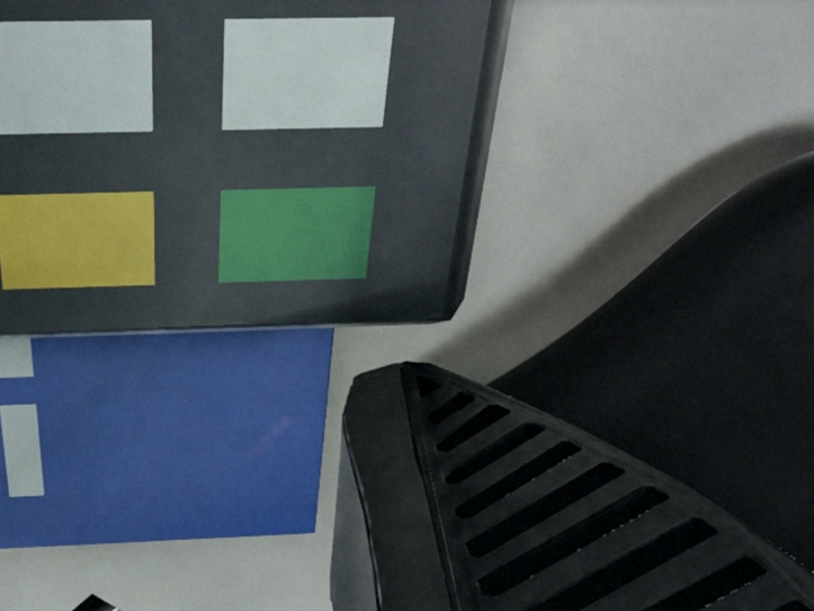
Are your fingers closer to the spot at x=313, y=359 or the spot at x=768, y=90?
the spot at x=313, y=359
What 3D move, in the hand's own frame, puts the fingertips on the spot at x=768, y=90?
right: 7.3 cm, up: 2.7 cm, forward: 3.4 cm
